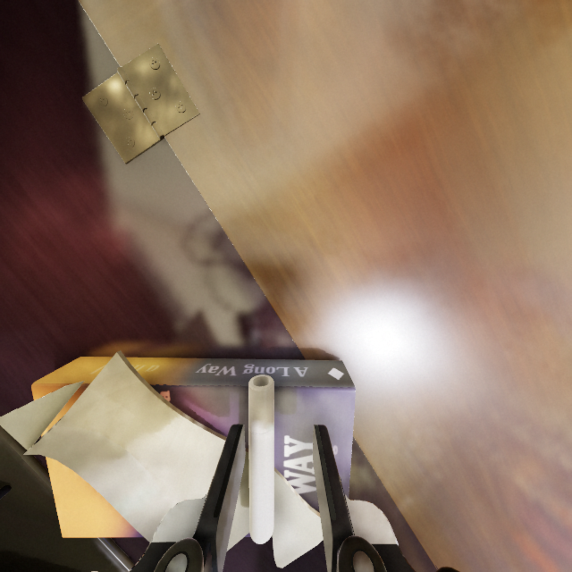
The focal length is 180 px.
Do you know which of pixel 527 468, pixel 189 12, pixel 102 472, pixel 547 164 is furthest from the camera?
pixel 527 468

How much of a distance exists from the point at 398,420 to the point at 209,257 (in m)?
0.189

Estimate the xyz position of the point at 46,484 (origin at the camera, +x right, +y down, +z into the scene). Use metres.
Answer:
(-0.183, 0.152, 0.139)

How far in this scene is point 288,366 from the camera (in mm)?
124

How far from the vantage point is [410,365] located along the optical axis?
139 millimetres

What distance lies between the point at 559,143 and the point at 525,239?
6.6 cm

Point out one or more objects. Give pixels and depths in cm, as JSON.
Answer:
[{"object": "white marker", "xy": [261, 499], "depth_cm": 9.5}, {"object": "off-white curved sheet", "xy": [105, 433], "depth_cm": 7.8}]

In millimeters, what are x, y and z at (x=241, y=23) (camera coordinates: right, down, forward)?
(-26, -153, 107)

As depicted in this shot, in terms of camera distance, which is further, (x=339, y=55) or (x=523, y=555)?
(x=523, y=555)

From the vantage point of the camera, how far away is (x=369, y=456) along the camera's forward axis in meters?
0.146

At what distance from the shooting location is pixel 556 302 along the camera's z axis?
0.139m

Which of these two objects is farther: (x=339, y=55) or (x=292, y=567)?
(x=292, y=567)

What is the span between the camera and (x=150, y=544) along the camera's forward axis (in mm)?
52

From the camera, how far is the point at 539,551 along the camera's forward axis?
0.552ft

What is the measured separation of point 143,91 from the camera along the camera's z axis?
0.354 feet

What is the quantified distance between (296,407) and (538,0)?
0.292 m

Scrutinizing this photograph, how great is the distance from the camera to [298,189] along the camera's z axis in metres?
0.119

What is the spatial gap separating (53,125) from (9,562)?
33.4cm
